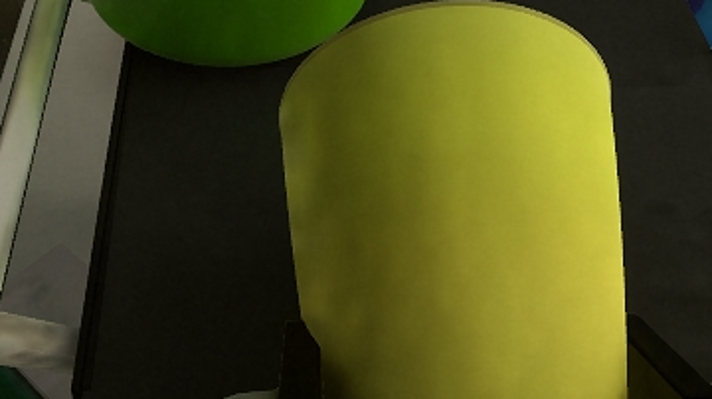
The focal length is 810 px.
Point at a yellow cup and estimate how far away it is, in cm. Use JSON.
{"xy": [424, 155], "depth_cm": 14.4}
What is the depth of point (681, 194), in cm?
24.0
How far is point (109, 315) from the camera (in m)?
0.209
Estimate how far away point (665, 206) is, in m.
0.237
